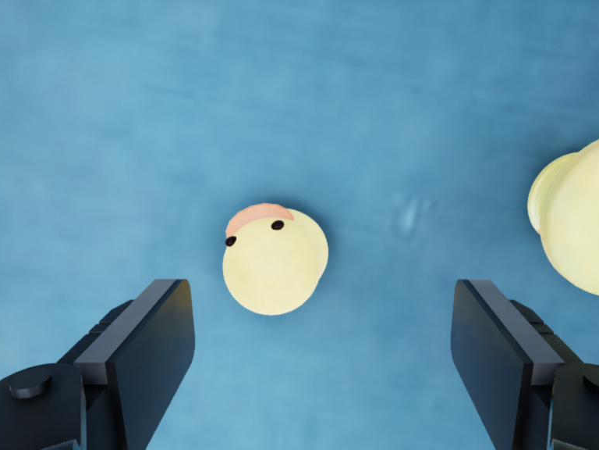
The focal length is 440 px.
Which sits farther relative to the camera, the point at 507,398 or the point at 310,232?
the point at 310,232

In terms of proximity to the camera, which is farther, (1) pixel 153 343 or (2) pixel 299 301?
(2) pixel 299 301

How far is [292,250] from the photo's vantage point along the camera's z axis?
0.128 m

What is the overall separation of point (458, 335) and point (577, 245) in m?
0.051

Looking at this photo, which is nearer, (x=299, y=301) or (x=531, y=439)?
(x=531, y=439)

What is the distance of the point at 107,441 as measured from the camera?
7.3 cm

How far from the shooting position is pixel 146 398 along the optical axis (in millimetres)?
84

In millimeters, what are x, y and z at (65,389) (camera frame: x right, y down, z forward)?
(-33, 23, 64)

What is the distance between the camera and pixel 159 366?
0.090 metres

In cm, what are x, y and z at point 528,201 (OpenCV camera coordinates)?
(7.9, -0.8, 14.8)

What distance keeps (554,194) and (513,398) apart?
7.1 centimetres

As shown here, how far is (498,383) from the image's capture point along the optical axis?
7.8 cm

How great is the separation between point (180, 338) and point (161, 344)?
0.038 feet

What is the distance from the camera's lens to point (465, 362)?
0.317ft

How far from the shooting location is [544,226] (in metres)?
0.124

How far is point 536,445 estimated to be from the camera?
0.067 m

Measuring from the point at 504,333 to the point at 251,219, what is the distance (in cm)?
8.3

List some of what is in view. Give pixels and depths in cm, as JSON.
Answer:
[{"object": "yellow duck", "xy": [256, 276], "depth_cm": 12.6}]
